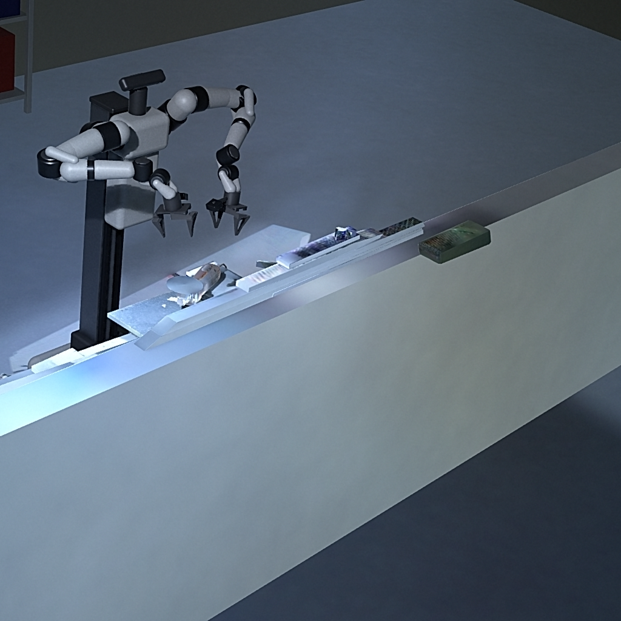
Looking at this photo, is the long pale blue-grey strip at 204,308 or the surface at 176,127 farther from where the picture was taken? The surface at 176,127.
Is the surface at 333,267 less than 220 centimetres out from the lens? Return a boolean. False
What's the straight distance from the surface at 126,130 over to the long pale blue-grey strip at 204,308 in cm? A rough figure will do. 93 centimetres.
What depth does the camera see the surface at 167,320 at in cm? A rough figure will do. 363 centimetres.
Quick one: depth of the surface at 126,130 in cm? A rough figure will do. 436 centimetres.
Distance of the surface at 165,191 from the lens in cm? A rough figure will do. 423 centimetres.
